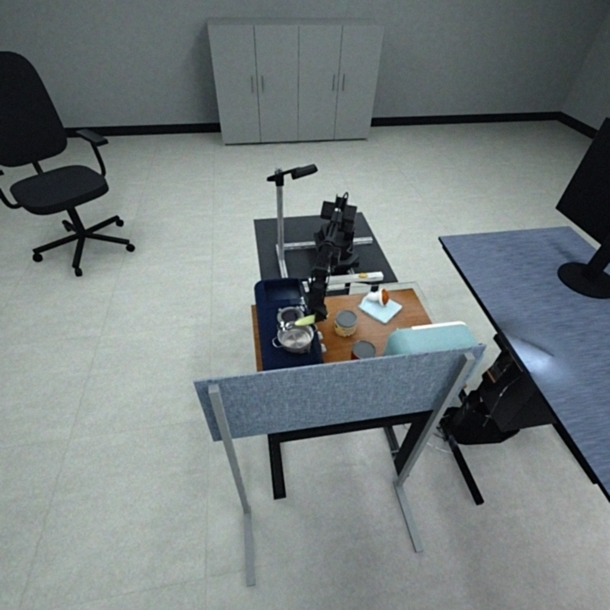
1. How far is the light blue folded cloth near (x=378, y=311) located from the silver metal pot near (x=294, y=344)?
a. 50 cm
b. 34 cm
b
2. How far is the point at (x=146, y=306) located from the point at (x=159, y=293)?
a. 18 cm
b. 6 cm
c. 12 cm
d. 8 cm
c
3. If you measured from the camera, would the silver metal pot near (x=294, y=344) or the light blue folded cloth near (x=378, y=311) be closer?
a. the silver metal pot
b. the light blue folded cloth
a
